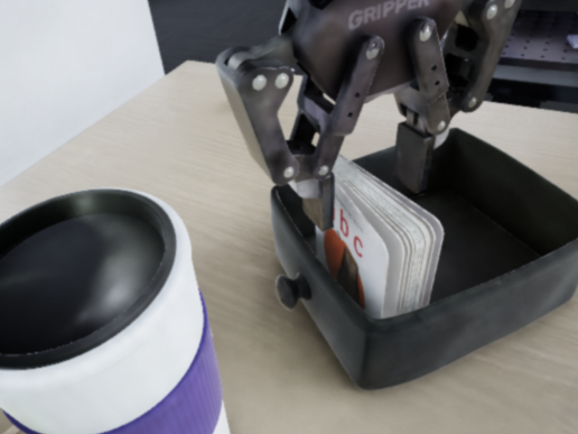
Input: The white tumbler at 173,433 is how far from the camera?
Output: 0.171 m.
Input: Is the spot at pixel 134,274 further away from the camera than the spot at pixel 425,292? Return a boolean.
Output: false
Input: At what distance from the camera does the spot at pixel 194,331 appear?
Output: That's 0.165 m.
